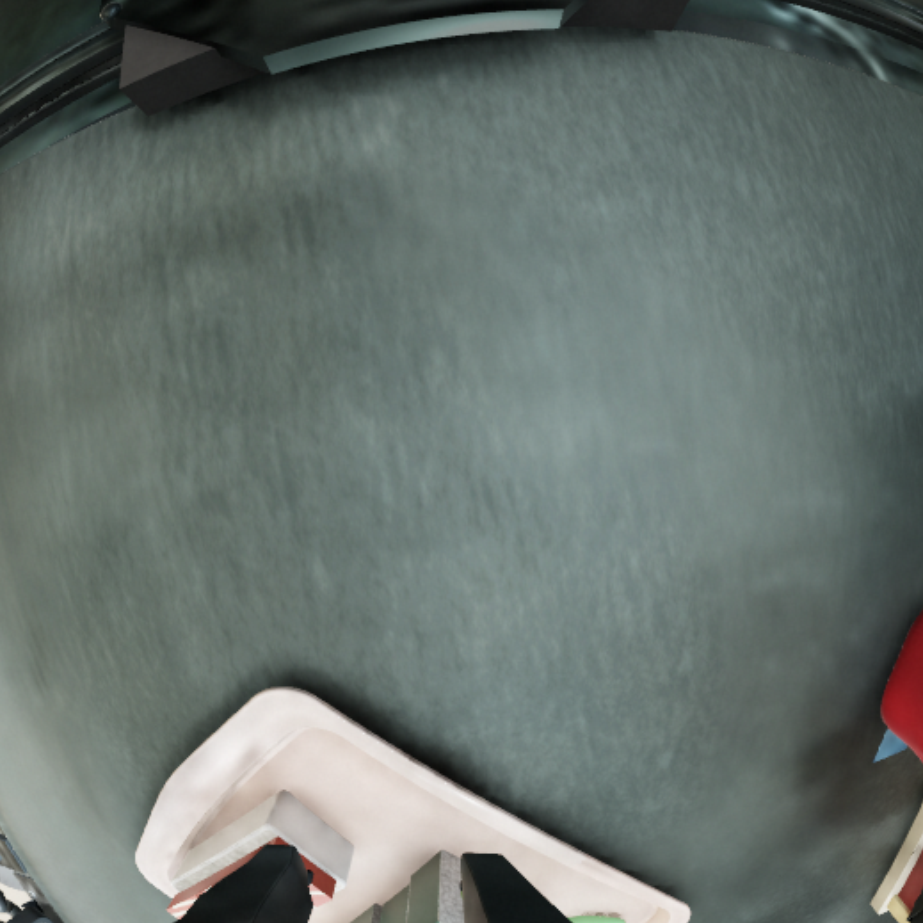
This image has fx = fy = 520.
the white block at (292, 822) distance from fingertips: 8.8 centimeters
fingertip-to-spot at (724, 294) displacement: Right 10.3 centimeters / up 13.3 centimeters / forward 6.4 centimeters
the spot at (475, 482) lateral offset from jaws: Right 2.2 centimeters
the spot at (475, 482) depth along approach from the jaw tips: 7.1 centimeters
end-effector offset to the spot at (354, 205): Left 1.4 centimeters / up 15.7 centimeters / forward 6.8 centimeters
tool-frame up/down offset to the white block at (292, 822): Down 4.4 centimeters
